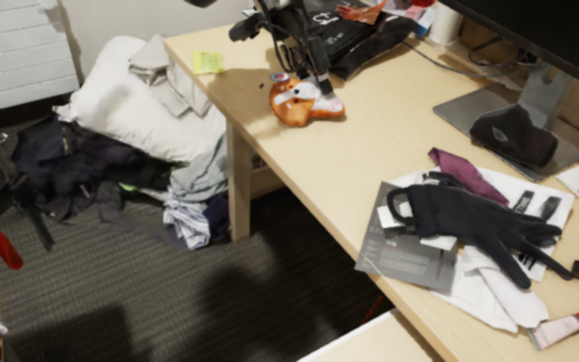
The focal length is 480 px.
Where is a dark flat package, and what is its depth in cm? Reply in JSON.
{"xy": [416, 264], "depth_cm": 64.8}
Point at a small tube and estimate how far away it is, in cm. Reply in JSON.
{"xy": [545, 332], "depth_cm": 58.4}
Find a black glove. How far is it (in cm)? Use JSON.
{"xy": [426, 205], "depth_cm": 67.7}
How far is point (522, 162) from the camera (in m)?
0.827
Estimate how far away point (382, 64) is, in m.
1.084
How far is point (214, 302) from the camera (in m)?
1.478
